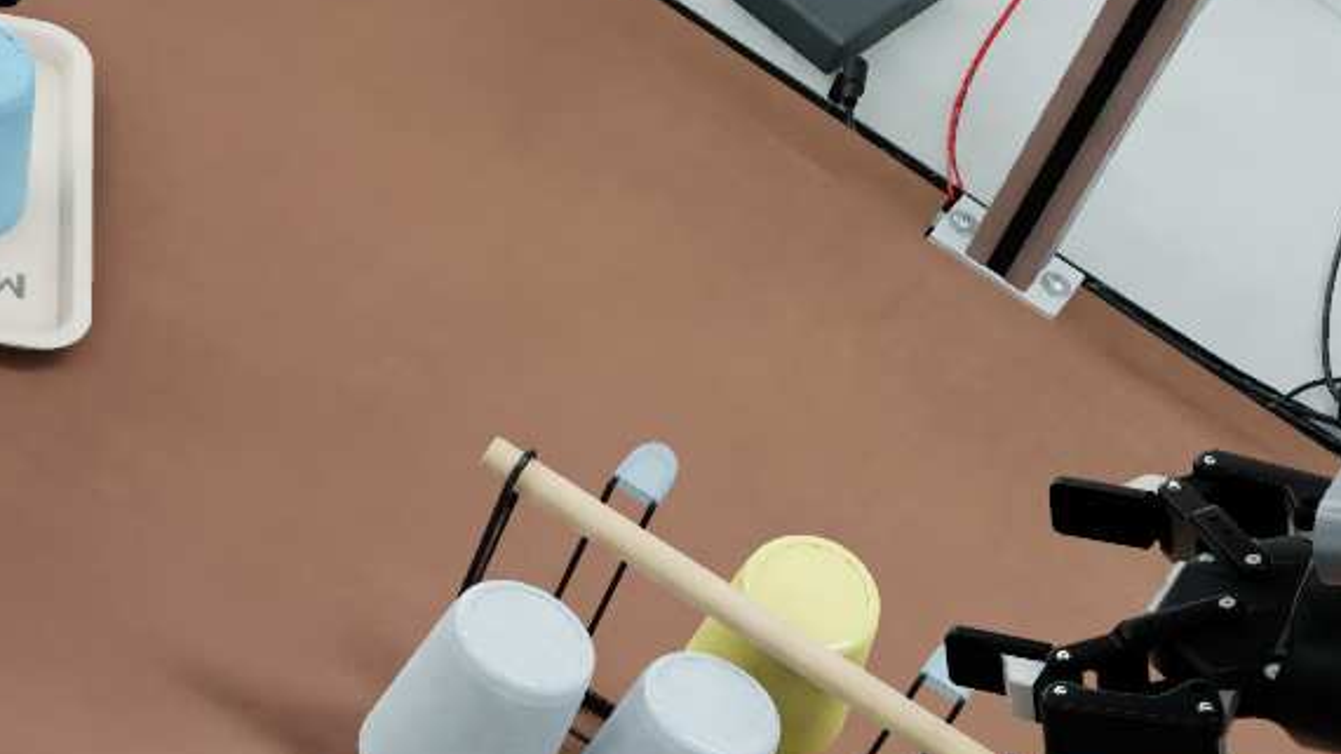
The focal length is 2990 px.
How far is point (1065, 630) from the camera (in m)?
1.468
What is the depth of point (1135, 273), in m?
1.662
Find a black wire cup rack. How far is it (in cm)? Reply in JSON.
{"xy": [595, 517], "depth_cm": 115.0}
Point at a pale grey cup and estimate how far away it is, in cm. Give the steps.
Location: (494, 724)
Endpoints: (402, 669), (558, 747)
Size in the image = sqrt((558 - 402)^2 + (747 - 669)^2) = 174 px
True size: about 6.6 cm
Distance from the camera = focal length * true size / size in the image = 2990 * 6.6 / 174 = 113.4 cm
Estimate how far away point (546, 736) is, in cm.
112.7
